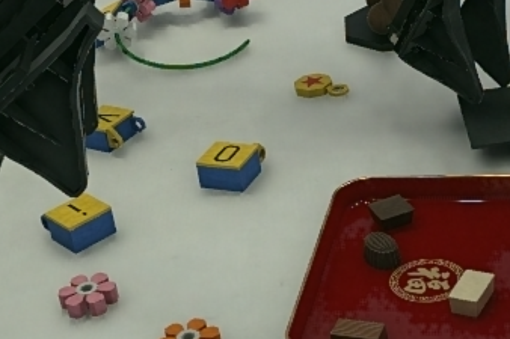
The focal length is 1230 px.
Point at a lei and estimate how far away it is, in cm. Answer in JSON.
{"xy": [127, 9], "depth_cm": 141.3}
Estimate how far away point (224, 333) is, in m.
0.90
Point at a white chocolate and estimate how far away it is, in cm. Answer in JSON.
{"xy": [476, 287], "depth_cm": 86.8}
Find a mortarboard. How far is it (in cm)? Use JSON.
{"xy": [506, 119], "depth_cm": 106.3}
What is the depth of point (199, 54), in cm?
136.0
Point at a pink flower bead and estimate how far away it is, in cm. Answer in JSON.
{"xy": [80, 297], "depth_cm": 94.9}
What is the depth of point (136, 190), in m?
1.11
